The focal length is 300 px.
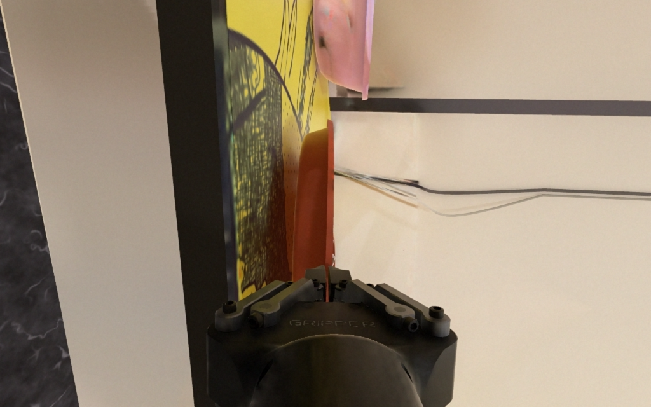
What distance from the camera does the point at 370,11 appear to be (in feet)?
1.246

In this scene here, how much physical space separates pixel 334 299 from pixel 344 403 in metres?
0.100

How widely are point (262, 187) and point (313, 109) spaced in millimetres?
269

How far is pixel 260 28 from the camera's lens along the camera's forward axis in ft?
0.739

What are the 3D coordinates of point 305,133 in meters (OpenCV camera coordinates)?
(-0.028, -0.098, 0.424)

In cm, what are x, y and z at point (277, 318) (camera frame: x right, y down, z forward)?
(-1.8, 4.3, 11.5)

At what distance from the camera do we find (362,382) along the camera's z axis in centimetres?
6.8

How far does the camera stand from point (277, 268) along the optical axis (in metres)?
0.307

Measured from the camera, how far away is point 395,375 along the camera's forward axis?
7.6 cm

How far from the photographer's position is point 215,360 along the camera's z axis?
0.347 ft

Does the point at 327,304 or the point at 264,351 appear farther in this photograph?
the point at 327,304

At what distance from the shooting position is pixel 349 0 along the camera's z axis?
393mm

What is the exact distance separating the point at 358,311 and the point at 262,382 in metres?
0.057

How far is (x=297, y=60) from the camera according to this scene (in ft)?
1.149

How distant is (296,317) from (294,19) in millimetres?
320

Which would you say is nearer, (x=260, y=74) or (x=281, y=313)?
(x=281, y=313)

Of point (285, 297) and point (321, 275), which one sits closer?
point (285, 297)
